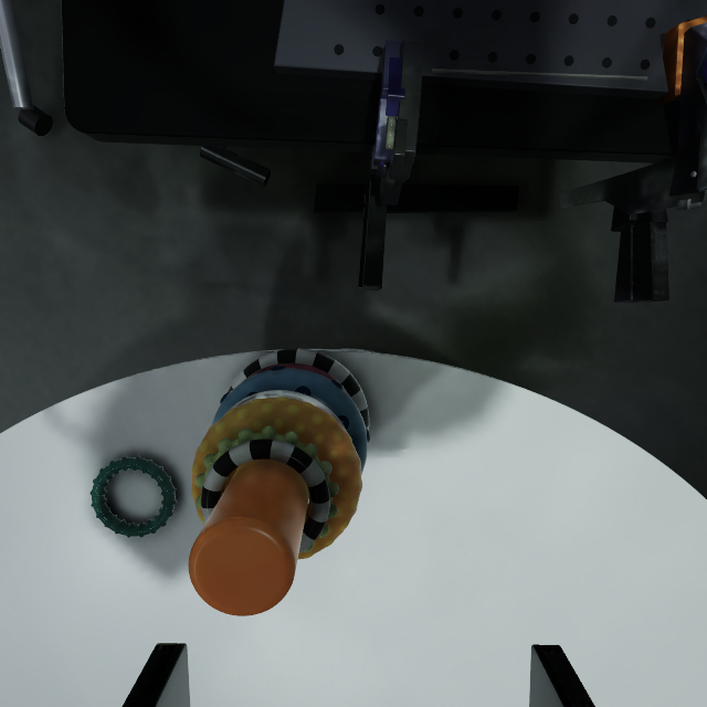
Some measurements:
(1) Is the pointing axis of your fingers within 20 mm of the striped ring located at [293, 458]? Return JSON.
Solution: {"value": false}
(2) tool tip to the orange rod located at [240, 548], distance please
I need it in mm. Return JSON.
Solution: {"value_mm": 59}
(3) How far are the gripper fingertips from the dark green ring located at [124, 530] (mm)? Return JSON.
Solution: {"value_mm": 290}
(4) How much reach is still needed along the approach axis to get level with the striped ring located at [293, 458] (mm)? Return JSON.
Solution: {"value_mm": 88}
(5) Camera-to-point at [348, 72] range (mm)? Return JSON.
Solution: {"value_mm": 315}
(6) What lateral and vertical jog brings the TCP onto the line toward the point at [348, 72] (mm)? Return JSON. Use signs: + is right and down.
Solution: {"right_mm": -5, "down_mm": -234}
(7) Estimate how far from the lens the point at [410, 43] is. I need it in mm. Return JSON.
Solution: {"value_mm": 284}
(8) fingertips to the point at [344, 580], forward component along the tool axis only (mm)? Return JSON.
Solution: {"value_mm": 230}
